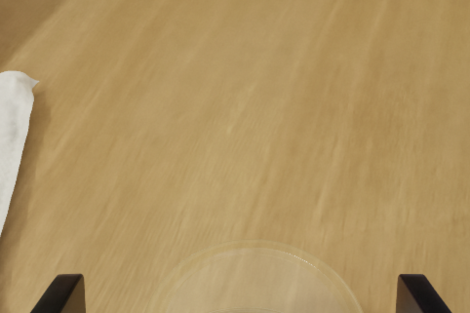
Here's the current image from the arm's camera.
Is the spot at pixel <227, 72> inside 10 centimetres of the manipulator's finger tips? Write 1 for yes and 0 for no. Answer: 0
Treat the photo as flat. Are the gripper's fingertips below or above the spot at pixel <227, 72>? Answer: below
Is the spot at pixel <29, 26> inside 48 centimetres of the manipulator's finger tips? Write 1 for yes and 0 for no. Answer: 1
